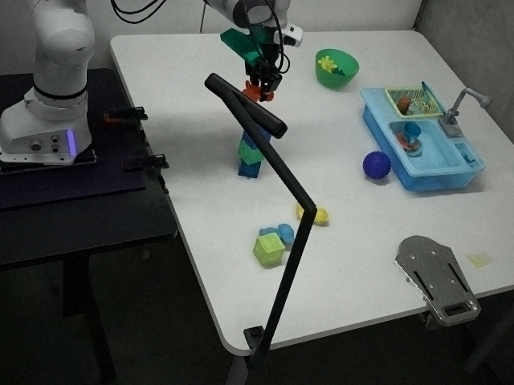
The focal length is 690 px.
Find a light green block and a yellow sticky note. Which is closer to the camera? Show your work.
Light green block: pixel (271, 242), depth ≈ 170.2 cm
Yellow sticky note: pixel (471, 251), depth ≈ 194.1 cm
Compare the depths: 170.2 < 194.1
Answer: light green block
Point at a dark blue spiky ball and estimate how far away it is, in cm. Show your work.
Position in the image: (381, 165)
Endpoints: (367, 155), (387, 175)
Size in the image = √((387 − 367)² + (175 − 155)²) = 28 px
Physical size ≈ 8.3 cm
Depth = focal length × physical size ÷ size in the image = 690 × 8.3 ÷ 28 = 204.5 cm
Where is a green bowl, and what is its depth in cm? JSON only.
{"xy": [348, 68], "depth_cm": 236.0}
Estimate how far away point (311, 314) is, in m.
1.648
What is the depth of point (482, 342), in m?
2.463
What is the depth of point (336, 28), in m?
2.592
